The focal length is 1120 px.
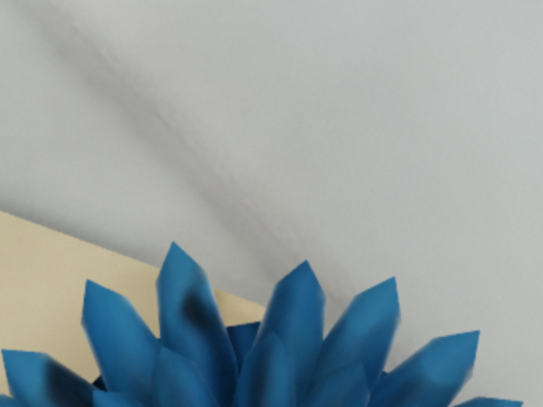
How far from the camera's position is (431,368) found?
4.01 inches

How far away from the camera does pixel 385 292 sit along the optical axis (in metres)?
0.10

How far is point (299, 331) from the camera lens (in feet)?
0.33

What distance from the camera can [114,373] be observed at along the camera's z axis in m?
0.10

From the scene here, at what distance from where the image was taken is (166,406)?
98 millimetres

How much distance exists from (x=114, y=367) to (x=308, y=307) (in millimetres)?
18

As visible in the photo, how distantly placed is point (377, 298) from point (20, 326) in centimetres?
7.3

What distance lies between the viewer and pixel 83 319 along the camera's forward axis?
102 millimetres

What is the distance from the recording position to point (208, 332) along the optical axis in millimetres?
102

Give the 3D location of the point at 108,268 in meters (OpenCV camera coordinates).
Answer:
(-0.024, 0.009, 0.162)

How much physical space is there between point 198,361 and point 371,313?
0.02 meters

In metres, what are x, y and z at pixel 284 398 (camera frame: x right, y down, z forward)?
(0.001, 0.017, 0.099)

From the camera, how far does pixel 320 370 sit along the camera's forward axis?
0.10m

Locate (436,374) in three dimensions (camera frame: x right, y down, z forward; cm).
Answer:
(1.5, 1.5, 10.2)

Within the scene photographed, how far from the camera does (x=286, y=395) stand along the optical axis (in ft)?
0.33

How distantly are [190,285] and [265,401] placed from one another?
0.041 ft
